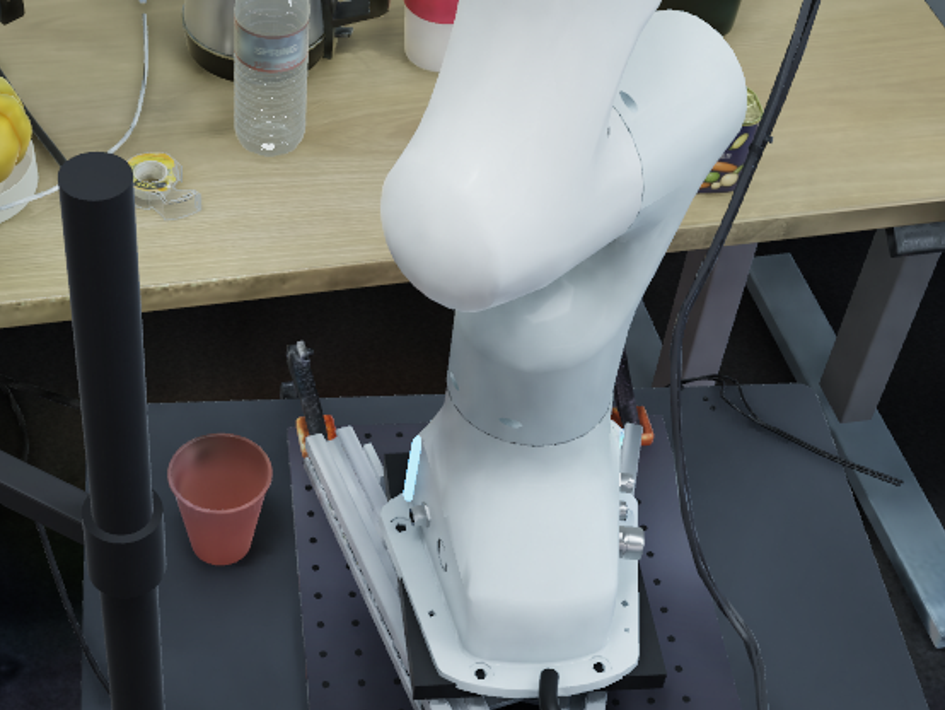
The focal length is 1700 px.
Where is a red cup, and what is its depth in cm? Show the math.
Position in the image: (219, 528)
Opposite edges: (205, 435), (248, 551)
Size in the image = sqrt((248 - 205)**2 + (551 - 435)**2) = 124 px
Physical size ~ 9.4 cm
Distance from the camera = focal length * physical size / size in the image = 1700 * 9.4 / 124 = 128.9 cm
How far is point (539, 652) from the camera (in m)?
1.127
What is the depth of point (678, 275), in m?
2.650
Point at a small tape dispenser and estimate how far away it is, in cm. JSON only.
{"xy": [185, 203], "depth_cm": 146.0}
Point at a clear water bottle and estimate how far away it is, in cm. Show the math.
Position in the image: (272, 28)
Opposite edges: (233, 78), (307, 78)
Size in the image = 307 - 233 = 74 px
Physical size ~ 6.4 cm
Distance from the camera = focal length * physical size / size in the image = 1700 * 6.4 / 74 = 147.0 cm
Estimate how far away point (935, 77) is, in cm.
165.1
